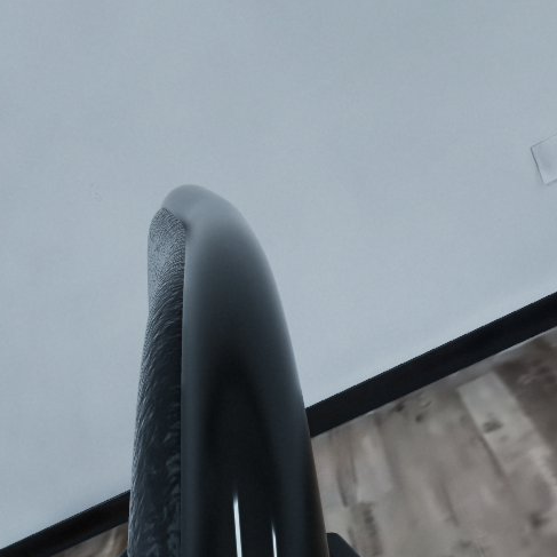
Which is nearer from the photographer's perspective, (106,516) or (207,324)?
(207,324)

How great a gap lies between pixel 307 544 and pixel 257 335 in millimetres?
37

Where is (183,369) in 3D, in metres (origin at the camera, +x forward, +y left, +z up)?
(0.111, 0.016, -0.016)

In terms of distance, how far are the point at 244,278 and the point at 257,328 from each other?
1.7cm

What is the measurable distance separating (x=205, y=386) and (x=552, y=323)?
1.56 meters

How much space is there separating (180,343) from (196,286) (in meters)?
0.01

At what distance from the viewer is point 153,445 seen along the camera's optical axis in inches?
4.05

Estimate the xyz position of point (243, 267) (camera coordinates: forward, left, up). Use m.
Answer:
(0.130, 0.007, 0.002)

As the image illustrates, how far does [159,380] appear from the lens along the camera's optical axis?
0.377ft

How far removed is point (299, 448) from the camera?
0.09 meters

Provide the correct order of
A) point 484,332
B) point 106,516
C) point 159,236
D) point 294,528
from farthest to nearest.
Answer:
point 106,516, point 484,332, point 159,236, point 294,528

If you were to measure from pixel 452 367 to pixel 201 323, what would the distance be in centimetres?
150.8

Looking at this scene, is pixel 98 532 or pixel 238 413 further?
pixel 98 532

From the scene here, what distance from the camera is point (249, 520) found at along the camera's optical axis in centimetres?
8.2

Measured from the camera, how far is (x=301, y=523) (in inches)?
3.30

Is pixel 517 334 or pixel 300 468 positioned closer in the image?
pixel 300 468

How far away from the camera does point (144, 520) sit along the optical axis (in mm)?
94

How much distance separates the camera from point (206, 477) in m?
0.09

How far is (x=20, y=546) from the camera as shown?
66.47 inches

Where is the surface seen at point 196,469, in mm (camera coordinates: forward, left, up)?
(91, 11, -27)

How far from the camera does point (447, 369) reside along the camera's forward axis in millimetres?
1551

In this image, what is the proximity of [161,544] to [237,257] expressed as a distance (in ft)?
0.20

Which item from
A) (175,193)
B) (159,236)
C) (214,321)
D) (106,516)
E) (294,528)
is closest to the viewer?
(294,528)
